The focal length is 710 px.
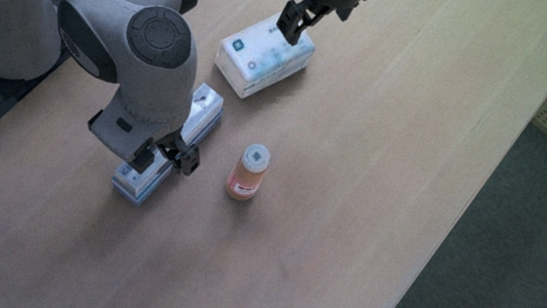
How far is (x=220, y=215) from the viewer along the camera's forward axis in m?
1.183

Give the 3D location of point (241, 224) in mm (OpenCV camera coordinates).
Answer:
(-53, 117, 1184)

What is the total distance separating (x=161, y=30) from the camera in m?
0.755

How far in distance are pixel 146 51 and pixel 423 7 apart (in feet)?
2.625

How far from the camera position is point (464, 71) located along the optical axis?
136.1 cm

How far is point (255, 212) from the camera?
119.5cm

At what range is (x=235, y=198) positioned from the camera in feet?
3.887

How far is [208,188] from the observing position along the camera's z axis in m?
1.195

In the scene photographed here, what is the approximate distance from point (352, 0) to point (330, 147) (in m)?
0.388

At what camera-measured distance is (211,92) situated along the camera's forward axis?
1.157m

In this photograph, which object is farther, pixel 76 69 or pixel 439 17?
pixel 439 17

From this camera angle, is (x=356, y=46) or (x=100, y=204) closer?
(x=100, y=204)

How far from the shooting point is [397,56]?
134.8cm

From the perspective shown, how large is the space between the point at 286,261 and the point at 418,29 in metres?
0.533

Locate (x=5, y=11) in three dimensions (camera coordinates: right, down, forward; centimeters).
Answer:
(-38.5, -20.4, 102.0)

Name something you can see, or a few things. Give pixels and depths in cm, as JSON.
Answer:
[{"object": "brown bottle", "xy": [240, 178], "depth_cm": 110.6}, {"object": "blue cookie box", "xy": [154, 184], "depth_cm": 115.2}, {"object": "white tissue pack", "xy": [252, 65], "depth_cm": 120.0}]

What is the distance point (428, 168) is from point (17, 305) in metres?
0.726
